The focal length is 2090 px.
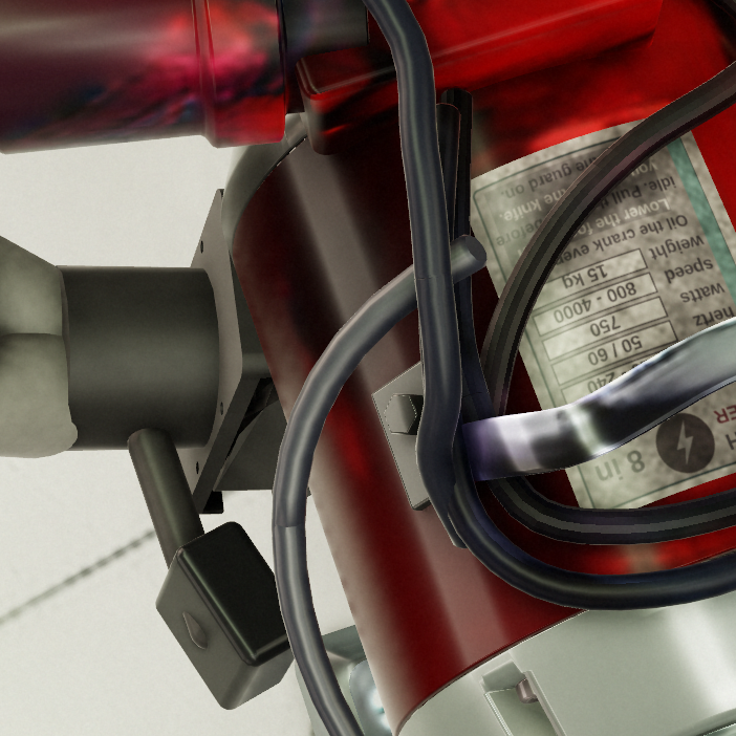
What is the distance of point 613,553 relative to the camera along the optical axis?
1.336 feet

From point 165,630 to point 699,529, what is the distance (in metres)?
0.555

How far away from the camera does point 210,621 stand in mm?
599

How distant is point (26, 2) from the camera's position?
1.324 ft

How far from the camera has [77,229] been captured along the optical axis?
0.997 metres

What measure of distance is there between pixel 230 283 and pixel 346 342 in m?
0.223

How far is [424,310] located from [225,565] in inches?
9.09

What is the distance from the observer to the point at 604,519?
400 mm

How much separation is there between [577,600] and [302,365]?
9.9 cm

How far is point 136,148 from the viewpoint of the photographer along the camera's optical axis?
1.011 metres

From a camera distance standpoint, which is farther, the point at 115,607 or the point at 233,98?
the point at 115,607

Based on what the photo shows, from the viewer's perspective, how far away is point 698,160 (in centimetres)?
43.4

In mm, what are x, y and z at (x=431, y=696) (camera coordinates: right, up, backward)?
(13, -68, -436)

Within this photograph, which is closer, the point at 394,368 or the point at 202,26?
the point at 202,26

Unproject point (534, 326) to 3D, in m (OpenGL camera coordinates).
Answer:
(0.034, 0.008, -0.423)

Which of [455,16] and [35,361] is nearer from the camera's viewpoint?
[455,16]

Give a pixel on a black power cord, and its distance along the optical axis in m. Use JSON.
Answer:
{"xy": [302, 431], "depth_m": 0.401}

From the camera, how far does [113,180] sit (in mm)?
1005
